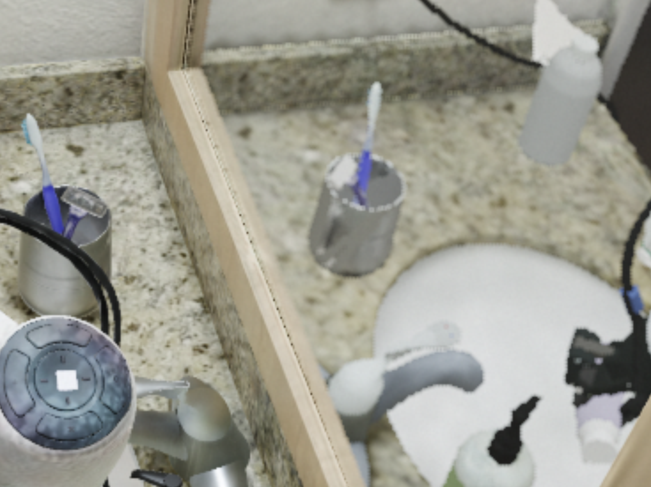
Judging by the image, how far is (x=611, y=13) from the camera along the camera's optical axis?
1.943ft

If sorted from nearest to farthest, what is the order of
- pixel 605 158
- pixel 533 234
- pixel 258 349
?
pixel 605 158 < pixel 533 234 < pixel 258 349

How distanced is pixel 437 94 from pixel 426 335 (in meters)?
0.158

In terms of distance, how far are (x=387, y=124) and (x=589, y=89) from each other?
0.812ft

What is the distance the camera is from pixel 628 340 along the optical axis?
2.011 ft

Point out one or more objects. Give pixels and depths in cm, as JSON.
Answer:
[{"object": "faucet", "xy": [213, 424], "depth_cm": 110.1}, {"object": "razor", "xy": [86, 202], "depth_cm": 120.1}, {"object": "tap", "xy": [219, 482], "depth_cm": 113.1}]

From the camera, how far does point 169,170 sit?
1.363 m

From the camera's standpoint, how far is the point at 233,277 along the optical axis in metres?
1.182

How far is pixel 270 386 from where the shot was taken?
3.670ft

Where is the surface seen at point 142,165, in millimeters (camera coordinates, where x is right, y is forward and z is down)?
(-195, 1408, -83)

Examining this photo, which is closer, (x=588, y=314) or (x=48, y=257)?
(x=588, y=314)

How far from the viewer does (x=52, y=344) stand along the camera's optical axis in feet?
2.160

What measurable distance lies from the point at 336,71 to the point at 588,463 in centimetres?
37.1

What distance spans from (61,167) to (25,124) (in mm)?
209

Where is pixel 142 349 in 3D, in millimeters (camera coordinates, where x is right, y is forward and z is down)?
(-171, 1240, 100)

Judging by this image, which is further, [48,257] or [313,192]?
[48,257]

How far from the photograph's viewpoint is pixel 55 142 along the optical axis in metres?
1.410

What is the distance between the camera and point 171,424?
3.649 ft
